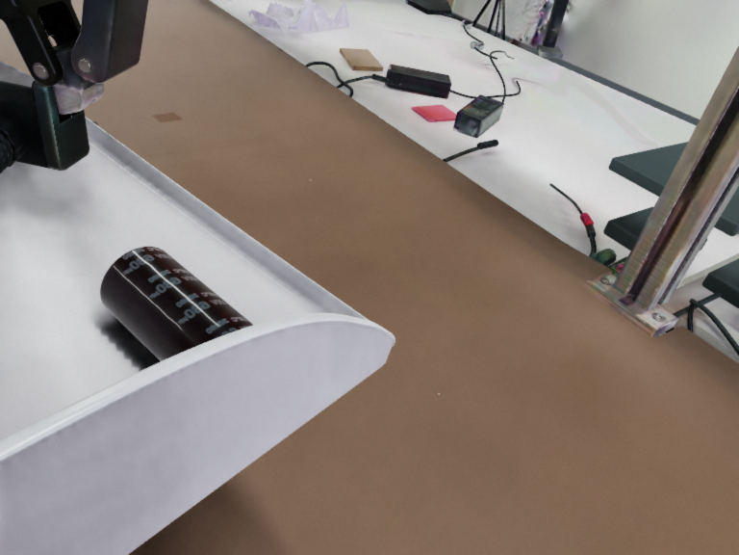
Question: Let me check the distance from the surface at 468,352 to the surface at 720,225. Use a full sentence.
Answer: The 3D distance between the surface at 468,352 and the surface at 720,225 comes to 49.6 cm.

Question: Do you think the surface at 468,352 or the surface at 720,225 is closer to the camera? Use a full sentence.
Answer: In the depth comparison of the surface at 468,352 and the surface at 720,225, the closer one is the surface at 468,352.

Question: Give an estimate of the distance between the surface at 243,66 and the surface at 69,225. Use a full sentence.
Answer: The straight-line distance between the surface at 243,66 and the surface at 69,225 is 74.0 cm.

